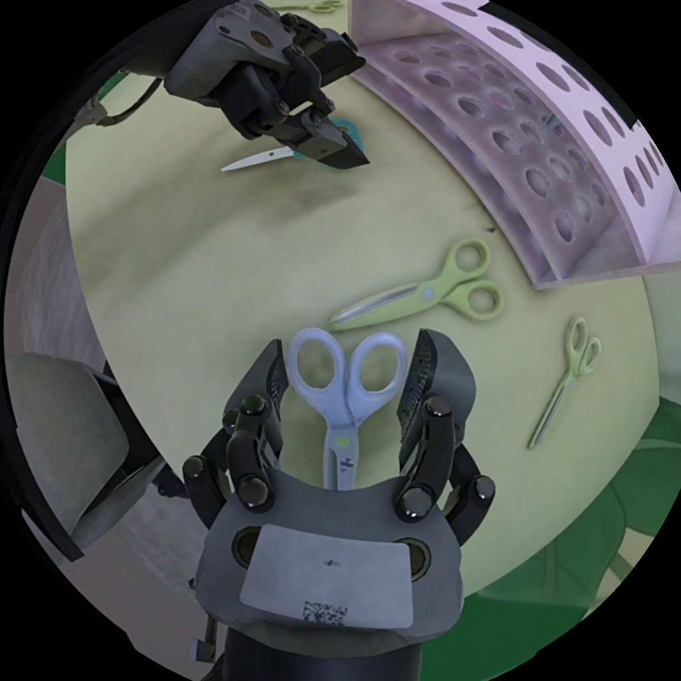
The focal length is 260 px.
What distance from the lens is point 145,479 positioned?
0.857 feet

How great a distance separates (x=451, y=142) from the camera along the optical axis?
6.12 inches

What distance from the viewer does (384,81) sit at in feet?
0.494

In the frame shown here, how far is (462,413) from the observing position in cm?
8.5

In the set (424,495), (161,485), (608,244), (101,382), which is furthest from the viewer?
(161,485)

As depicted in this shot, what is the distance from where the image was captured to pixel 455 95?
12.0 centimetres

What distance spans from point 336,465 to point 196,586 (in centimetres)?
11.2

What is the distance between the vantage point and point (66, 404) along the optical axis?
0.142m

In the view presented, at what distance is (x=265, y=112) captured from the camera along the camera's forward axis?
68 millimetres

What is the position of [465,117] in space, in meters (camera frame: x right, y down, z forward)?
(0.093, -0.166, 0.122)

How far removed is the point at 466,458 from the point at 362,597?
61 millimetres

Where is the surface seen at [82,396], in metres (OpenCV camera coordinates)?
(-0.282, 0.061, 0.173)

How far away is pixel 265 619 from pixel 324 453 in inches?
4.30

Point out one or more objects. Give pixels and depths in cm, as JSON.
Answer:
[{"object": "light blue scissors", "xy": [341, 466], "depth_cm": 14.0}, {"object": "teal scissors", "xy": [275, 154], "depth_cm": 16.3}, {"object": "green scissors", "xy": [387, 309], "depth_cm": 16.7}]

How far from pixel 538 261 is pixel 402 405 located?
17.0cm

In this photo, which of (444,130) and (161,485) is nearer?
(444,130)

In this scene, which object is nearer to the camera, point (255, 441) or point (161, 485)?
point (255, 441)

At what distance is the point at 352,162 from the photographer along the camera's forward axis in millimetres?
130
